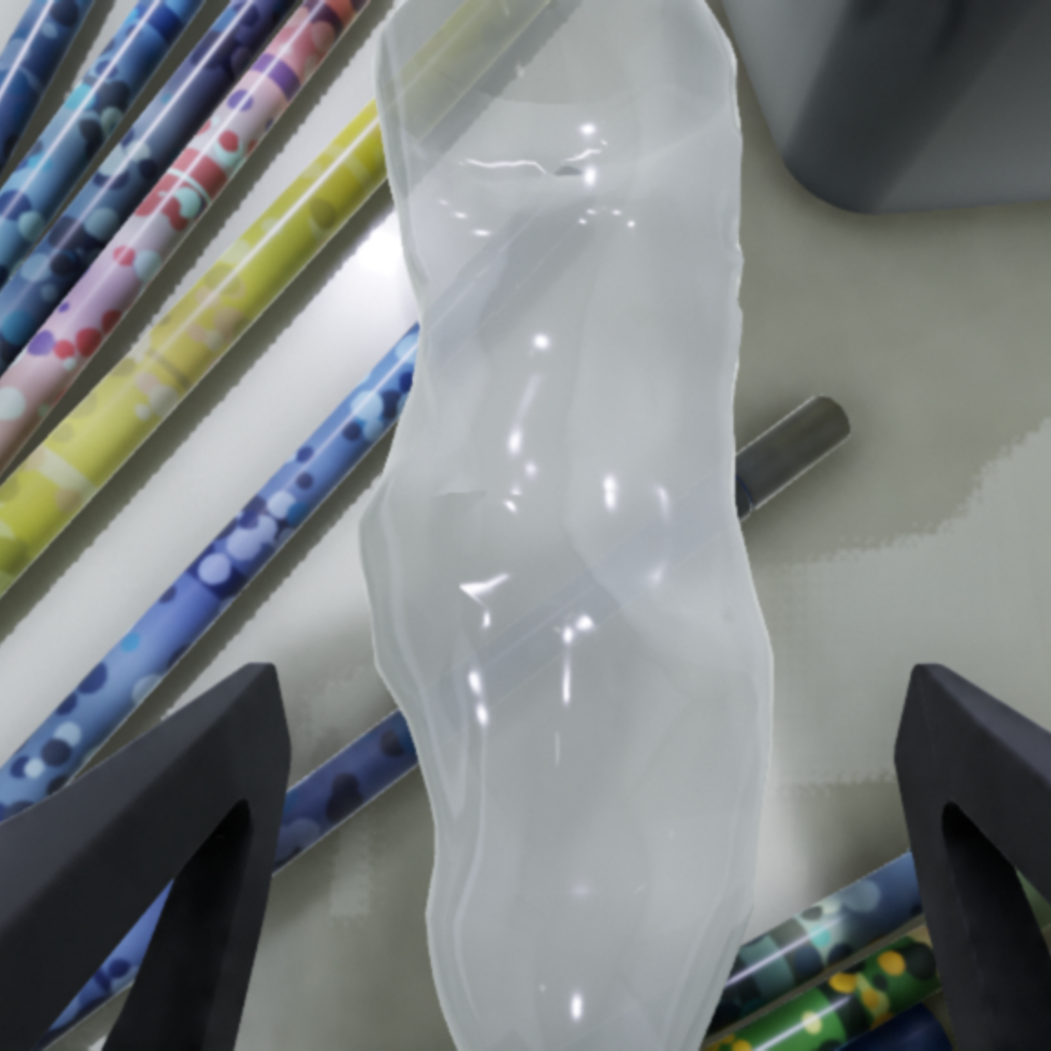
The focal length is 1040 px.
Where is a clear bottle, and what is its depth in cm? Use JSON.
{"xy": [524, 582], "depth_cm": 11.3}
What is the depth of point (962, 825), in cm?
10.2
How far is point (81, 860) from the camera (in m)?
0.071
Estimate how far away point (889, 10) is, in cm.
13.8
